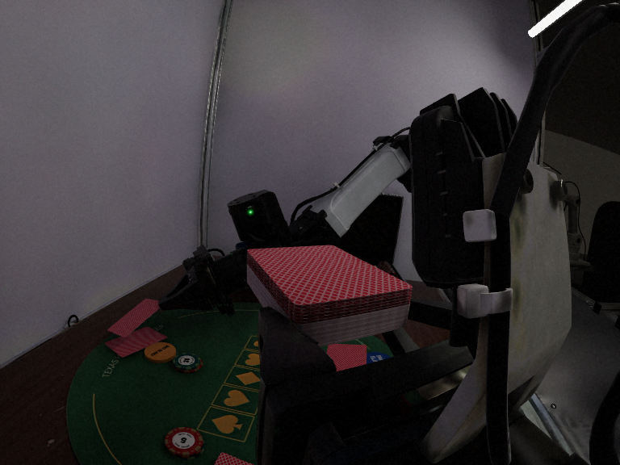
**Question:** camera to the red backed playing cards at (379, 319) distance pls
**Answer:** 14.0 cm

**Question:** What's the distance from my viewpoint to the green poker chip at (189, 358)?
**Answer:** 39.1 cm

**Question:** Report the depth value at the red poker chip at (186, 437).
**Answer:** 25.3 cm

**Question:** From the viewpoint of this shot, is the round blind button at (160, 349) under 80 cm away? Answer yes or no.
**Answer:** Yes

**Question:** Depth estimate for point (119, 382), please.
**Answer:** 31.9 cm

